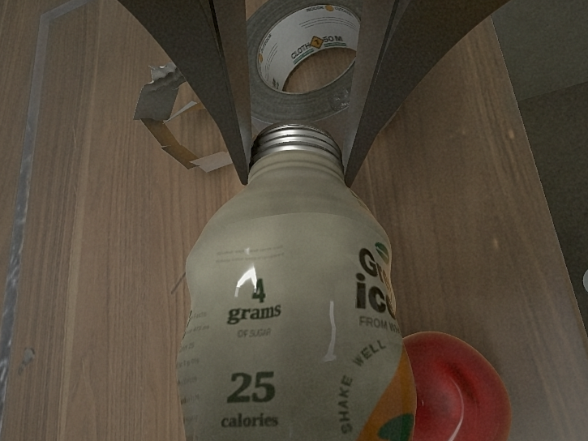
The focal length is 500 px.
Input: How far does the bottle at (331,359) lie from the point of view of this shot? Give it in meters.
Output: About 0.127 m
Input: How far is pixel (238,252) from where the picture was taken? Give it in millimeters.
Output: About 147 mm
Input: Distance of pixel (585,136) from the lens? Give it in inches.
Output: About 45.5 in
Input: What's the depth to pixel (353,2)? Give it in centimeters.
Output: About 36.5 cm
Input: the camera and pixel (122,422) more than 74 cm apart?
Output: No
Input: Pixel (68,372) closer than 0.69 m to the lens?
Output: Yes
